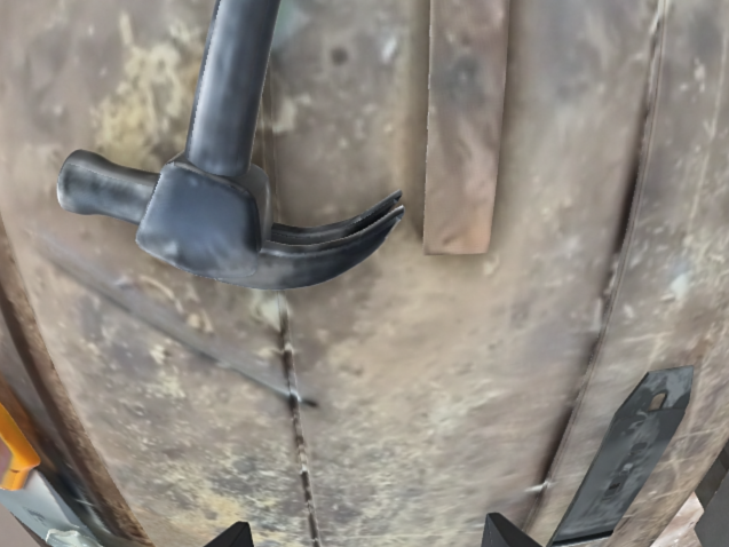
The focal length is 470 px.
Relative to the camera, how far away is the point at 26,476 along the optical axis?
28.6cm

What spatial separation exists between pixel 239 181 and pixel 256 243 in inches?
0.78

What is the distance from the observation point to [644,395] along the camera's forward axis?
0.695 ft

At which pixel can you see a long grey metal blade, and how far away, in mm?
(588, 515), 268 mm

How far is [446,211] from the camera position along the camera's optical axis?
0.497 ft

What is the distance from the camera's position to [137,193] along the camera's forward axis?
0.140 metres

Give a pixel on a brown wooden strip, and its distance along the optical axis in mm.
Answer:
(470, 106), 134 mm

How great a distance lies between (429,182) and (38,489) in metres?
0.384

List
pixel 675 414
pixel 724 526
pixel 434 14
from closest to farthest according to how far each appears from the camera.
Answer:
pixel 434 14, pixel 675 414, pixel 724 526

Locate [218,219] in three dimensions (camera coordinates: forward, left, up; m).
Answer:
(0.140, 0.045, 0.016)

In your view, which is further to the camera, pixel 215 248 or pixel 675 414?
pixel 675 414

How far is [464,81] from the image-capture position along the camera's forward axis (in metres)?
0.130

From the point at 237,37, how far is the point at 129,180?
6.0 centimetres

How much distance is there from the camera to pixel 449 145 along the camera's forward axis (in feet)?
0.461

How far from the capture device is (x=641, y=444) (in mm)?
231

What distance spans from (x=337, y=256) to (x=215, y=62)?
0.069 meters

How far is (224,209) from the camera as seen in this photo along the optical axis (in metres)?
0.138

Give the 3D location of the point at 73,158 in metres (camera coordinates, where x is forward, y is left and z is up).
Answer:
(0.137, 0.100, 0.036)

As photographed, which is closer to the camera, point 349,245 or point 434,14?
point 434,14
